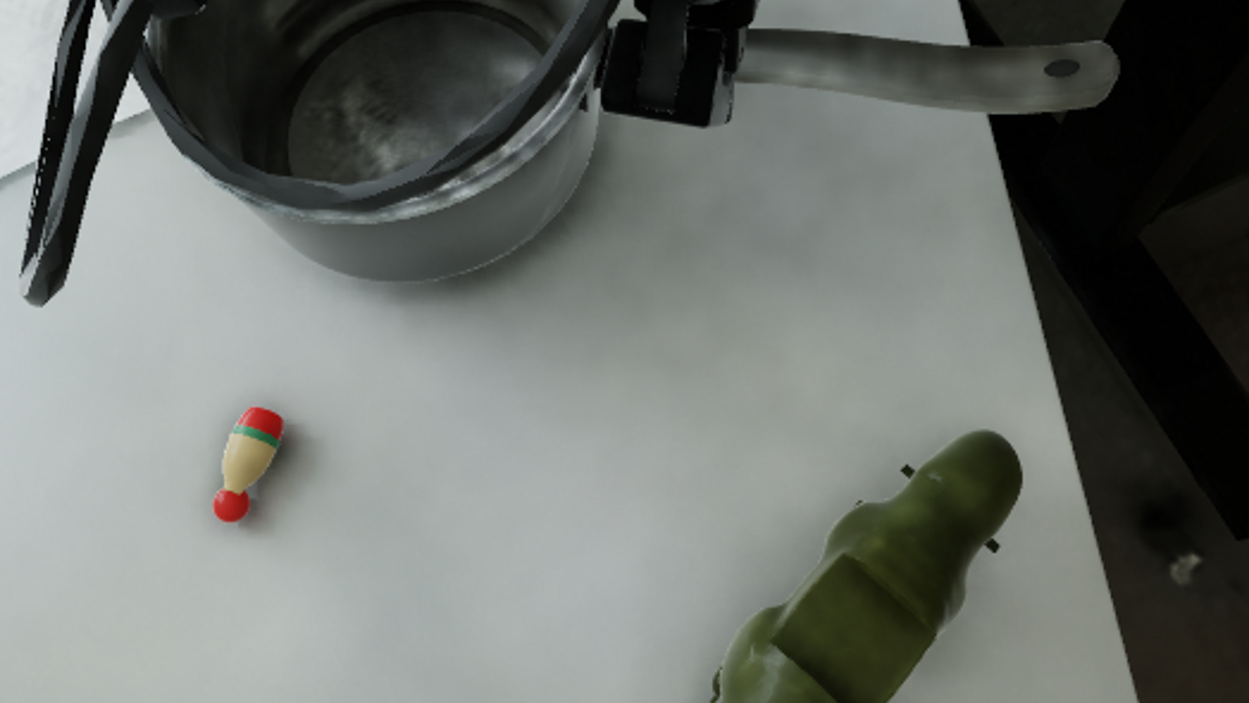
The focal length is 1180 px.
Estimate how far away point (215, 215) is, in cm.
44.9
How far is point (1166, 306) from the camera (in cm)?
107.3
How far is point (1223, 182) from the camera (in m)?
1.059
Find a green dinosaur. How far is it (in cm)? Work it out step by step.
Pixel: (785, 699)
Edge pixels: (755, 613), (889, 701)
Apparent span = √((889 - 755)² + (701 - 613)²) = 160 px
Physical span ≈ 4.3 cm
Depth = focal length × physical span / apparent span = 1180 × 4.3 / 160 = 31.7 cm
